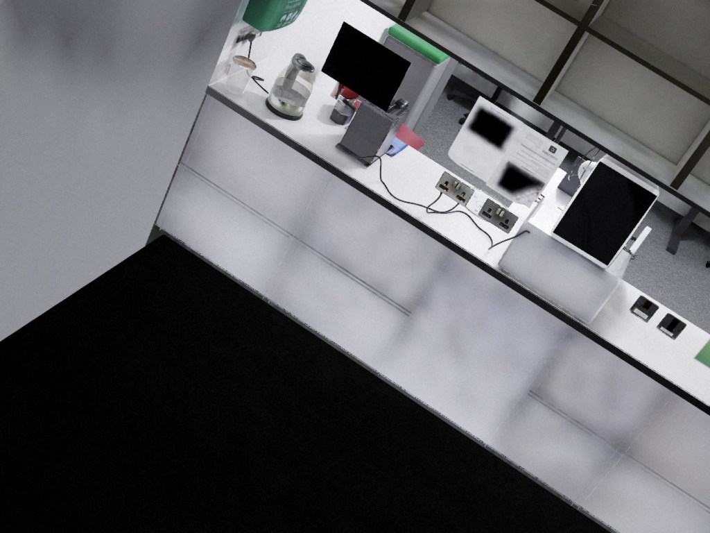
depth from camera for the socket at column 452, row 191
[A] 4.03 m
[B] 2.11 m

[A]

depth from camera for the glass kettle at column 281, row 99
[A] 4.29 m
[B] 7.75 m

[A]

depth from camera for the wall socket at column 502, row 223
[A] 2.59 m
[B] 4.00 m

[B]

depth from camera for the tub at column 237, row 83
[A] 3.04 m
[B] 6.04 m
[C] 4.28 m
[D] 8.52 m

[C]

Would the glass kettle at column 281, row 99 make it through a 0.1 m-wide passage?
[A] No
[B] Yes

[A]

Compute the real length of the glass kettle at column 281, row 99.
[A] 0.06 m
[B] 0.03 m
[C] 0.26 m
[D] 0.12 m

[C]

